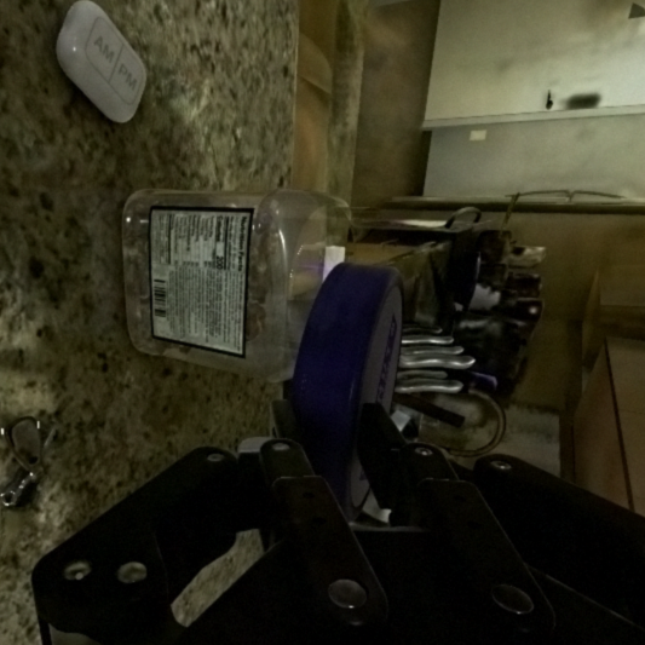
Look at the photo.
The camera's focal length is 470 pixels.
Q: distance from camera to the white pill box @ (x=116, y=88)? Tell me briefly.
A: Maybe 30.0 centimetres.
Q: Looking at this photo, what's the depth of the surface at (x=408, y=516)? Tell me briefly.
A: About 12.9 centimetres from the camera.
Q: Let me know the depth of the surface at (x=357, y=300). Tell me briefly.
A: Depth: 17.8 centimetres.
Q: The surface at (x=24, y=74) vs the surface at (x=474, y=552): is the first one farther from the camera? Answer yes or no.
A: Yes
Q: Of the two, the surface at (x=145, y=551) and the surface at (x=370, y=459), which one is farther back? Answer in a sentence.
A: The surface at (x=370, y=459) is the farther one.
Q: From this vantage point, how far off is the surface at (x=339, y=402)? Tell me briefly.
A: 16.2 centimetres or so.
